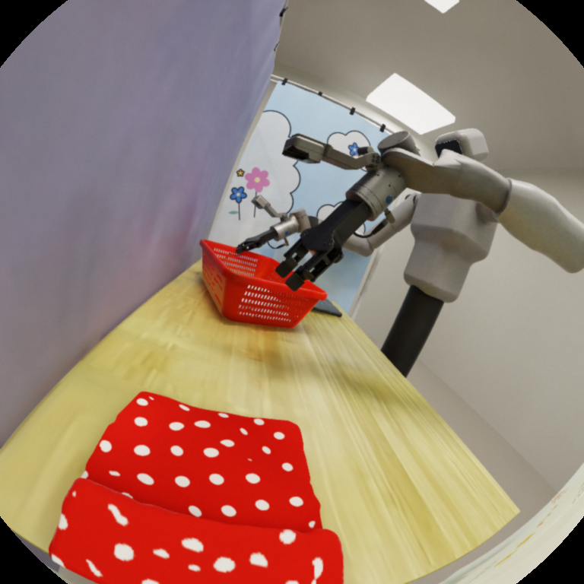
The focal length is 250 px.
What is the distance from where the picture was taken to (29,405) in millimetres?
125

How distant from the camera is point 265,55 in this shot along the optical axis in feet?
1.65

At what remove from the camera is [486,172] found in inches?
10.22

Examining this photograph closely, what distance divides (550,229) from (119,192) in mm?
564

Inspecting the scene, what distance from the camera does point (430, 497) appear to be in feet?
0.66

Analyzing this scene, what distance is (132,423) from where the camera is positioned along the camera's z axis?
0.564 ft

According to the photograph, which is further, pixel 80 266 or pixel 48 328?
pixel 80 266

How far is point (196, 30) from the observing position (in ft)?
0.57

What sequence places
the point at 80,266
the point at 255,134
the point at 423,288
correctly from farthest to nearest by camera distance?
the point at 255,134 > the point at 423,288 > the point at 80,266

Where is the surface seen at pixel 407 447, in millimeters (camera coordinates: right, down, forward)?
(166, 224, 292)

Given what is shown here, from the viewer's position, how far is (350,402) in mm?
375

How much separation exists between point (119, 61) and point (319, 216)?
3.107 feet

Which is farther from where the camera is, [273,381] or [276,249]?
[276,249]

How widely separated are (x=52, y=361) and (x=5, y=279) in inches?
4.54

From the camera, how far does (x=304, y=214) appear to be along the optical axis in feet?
2.79

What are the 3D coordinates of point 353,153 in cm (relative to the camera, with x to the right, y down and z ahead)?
(26.0, -58.6, 94.7)

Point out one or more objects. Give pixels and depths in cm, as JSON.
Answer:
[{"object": "red plastic basket", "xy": [222, 284], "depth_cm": 49.7}]

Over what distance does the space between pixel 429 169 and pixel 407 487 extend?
40.3 centimetres
